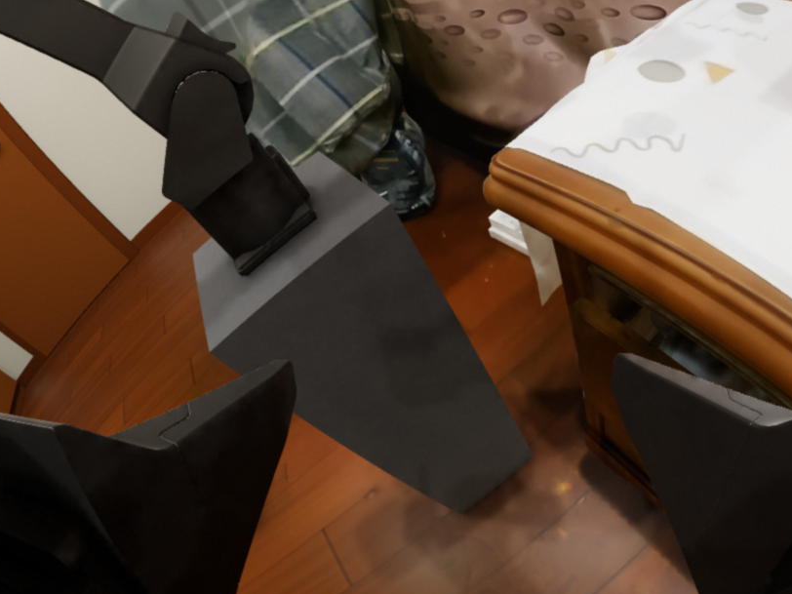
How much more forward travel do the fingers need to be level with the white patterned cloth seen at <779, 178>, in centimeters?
6 cm.
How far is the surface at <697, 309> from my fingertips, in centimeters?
11 cm.
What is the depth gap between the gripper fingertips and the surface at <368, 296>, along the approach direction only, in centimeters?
16 cm.
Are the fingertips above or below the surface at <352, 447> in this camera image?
Above.
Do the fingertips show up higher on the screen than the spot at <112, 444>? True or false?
True.
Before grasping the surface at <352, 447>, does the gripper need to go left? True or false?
True.
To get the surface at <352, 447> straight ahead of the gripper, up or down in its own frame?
Down.
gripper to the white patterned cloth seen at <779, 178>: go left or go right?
Right.
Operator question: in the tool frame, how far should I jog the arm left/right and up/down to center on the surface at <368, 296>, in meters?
Left: 0.04 m; down: 0.03 m.
